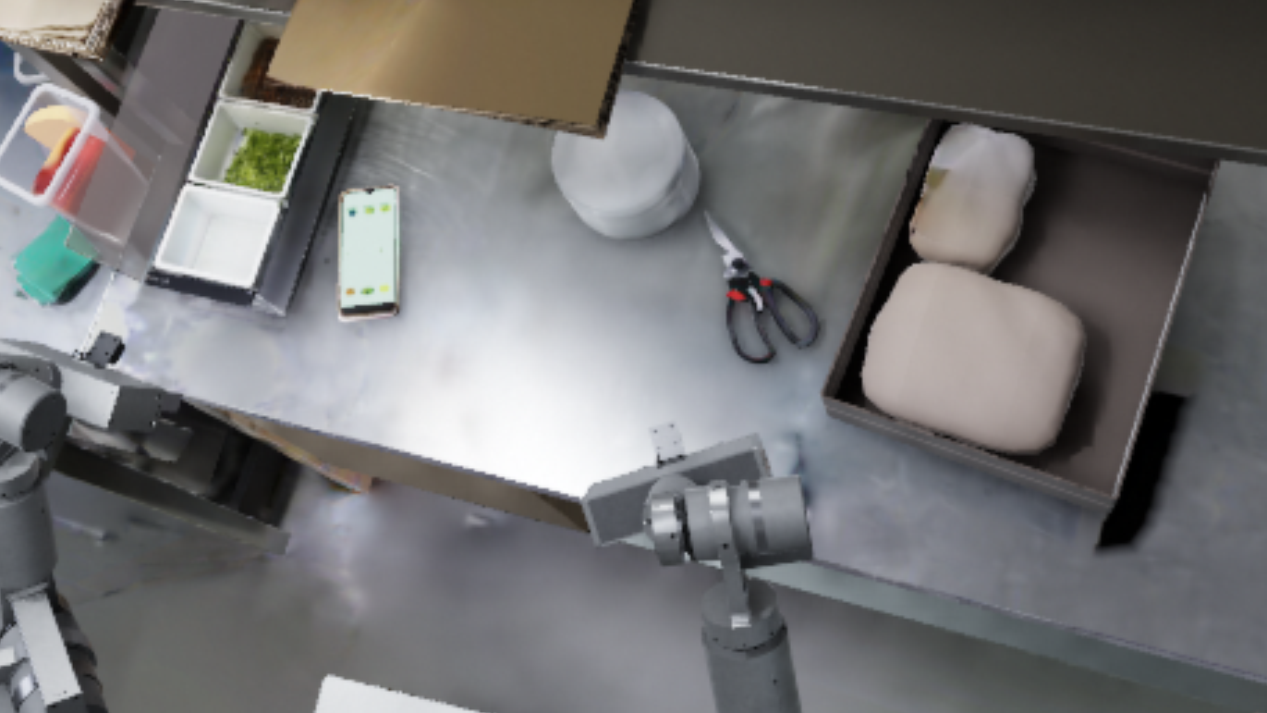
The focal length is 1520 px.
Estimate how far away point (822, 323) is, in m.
1.63
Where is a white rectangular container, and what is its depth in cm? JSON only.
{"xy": [203, 239], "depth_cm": 185.0}
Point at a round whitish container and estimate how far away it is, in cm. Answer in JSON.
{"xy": [658, 142], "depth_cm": 166.6}
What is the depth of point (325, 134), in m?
1.83
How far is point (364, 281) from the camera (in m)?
1.78
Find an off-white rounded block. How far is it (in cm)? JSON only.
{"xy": [1002, 387], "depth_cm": 148.2}
